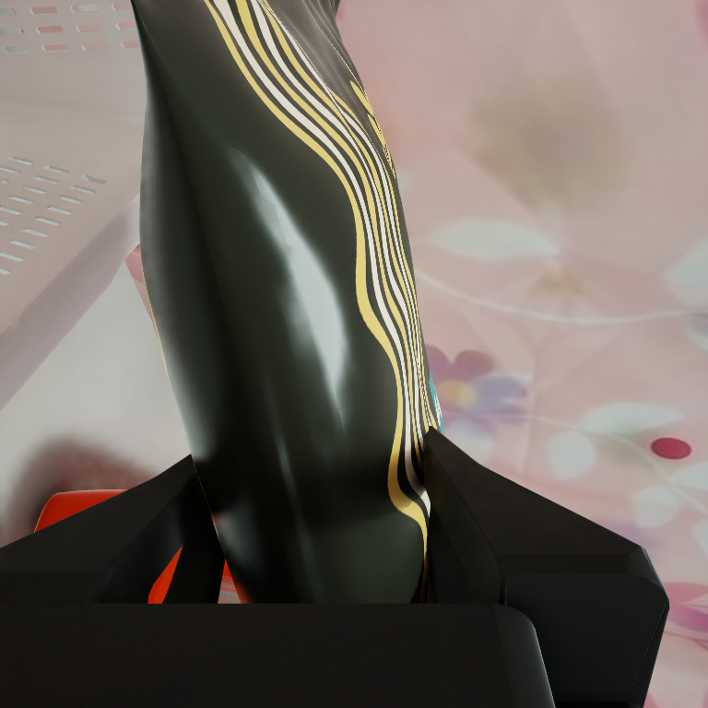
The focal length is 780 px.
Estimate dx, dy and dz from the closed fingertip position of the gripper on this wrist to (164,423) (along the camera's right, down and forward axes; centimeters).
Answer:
(-12.6, 2.7, 37.8)

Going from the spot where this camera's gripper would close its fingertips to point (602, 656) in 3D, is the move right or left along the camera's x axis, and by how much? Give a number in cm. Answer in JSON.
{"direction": "right", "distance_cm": 3.7}

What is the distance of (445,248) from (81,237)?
19.7cm

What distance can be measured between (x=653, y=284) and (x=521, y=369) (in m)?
0.114

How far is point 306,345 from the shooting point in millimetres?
116

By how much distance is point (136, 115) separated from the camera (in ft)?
1.021

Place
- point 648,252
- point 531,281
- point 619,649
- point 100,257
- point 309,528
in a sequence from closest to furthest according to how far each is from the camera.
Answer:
point 619,649, point 309,528, point 100,257, point 648,252, point 531,281

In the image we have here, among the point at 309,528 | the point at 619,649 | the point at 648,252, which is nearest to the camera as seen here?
the point at 619,649

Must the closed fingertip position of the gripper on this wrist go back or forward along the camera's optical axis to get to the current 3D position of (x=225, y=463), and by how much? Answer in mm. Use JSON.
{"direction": "back", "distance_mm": 50}

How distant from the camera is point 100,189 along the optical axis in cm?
28.8

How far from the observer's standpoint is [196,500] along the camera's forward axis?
13.8cm

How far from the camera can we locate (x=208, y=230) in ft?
0.345

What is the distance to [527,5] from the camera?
0.287 meters

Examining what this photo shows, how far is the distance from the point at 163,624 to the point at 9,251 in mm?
208

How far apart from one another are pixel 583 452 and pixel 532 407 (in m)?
0.055

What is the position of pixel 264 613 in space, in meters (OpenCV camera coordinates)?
(-0.010, 0.030, 0.089)

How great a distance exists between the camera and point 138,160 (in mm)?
302

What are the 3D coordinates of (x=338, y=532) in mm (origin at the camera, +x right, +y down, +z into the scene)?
(-2, 29, 126)

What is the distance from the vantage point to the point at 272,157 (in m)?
0.108

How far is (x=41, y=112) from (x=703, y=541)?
20.04 inches

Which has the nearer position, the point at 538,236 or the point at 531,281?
the point at 538,236

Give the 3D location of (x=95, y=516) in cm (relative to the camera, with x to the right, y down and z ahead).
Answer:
(-3.8, 2.4, 11.5)

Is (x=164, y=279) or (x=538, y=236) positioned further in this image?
(x=538, y=236)

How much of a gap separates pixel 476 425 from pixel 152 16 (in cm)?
46.1

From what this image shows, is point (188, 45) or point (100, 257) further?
point (100, 257)

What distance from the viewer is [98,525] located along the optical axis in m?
0.111

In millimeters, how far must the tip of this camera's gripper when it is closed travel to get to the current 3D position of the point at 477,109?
212
